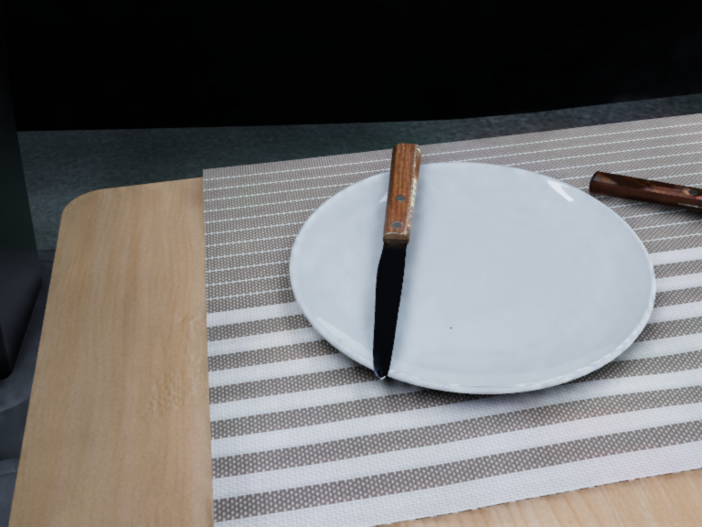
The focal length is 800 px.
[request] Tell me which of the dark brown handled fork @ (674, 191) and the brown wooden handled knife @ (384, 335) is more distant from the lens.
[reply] the dark brown handled fork
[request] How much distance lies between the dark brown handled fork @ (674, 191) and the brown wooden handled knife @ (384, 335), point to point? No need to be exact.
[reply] 23 cm
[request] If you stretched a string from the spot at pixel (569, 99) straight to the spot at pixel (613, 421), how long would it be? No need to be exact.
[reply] 120 cm
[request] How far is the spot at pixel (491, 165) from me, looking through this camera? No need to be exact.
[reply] 53 cm
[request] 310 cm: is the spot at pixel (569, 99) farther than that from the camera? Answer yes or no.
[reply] no
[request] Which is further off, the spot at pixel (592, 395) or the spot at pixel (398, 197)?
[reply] the spot at pixel (398, 197)
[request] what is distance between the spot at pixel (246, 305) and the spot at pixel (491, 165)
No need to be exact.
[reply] 19 cm
